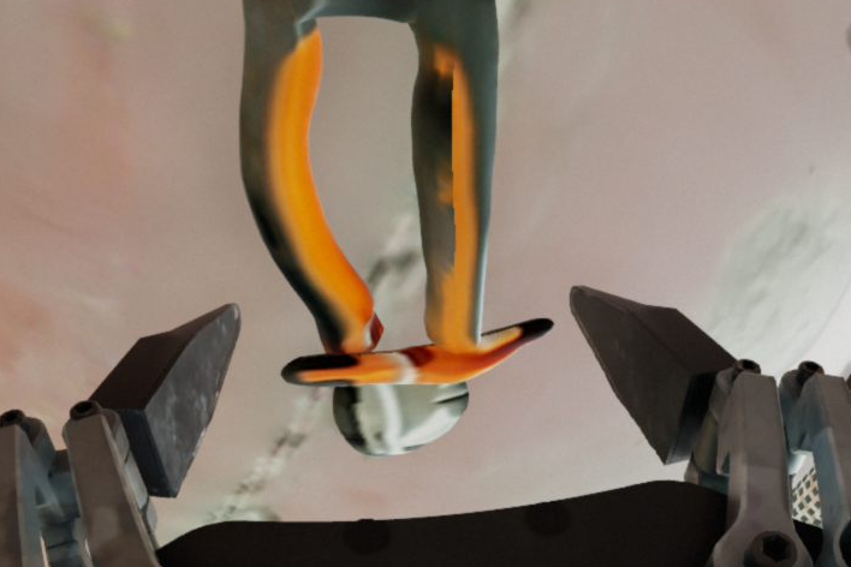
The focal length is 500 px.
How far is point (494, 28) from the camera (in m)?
0.11
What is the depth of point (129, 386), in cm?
7.9
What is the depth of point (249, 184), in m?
0.13
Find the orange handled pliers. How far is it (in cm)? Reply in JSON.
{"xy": [280, 180], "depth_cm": 12.8}
